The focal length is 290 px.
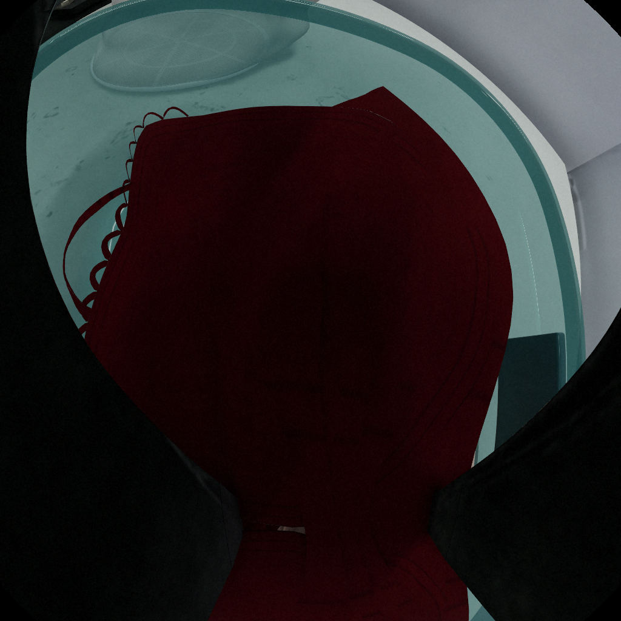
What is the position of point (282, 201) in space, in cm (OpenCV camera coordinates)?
(-0.7, -2.8, 7.0)

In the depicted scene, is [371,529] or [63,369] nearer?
[63,369]

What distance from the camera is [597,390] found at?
20 mm

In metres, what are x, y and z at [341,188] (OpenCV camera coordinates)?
(0.008, -0.032, 0.071)

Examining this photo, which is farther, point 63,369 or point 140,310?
point 140,310

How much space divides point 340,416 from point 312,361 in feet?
0.048

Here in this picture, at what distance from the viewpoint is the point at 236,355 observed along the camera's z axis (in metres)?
0.062

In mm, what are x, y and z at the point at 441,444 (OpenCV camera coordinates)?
(33, 34, 61)

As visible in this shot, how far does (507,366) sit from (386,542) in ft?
0.347

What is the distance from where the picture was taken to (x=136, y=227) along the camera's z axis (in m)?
0.071

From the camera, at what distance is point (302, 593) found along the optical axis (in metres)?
0.052

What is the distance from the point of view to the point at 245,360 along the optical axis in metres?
0.062

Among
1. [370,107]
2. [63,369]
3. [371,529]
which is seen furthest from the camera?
[370,107]

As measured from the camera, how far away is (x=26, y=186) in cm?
1.2

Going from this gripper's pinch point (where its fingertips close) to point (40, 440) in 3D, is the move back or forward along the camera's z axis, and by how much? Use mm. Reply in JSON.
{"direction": "back", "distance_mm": 46}

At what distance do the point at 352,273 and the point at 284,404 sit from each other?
34mm

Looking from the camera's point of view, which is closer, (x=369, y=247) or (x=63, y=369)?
(x=63, y=369)

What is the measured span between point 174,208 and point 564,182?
0.568 meters

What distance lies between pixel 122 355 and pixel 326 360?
54 mm

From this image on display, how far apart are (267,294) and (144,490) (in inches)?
1.88

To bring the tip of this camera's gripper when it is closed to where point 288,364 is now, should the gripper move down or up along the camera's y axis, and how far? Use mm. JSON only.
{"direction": "up", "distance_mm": 36}

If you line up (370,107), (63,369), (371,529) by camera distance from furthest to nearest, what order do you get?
(370,107), (371,529), (63,369)

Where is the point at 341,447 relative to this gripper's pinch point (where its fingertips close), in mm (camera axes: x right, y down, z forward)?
(1, -17, 1)

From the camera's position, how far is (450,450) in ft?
0.198

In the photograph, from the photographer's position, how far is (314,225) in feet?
0.220

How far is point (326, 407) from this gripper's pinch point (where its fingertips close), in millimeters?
26

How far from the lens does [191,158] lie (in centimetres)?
7.5
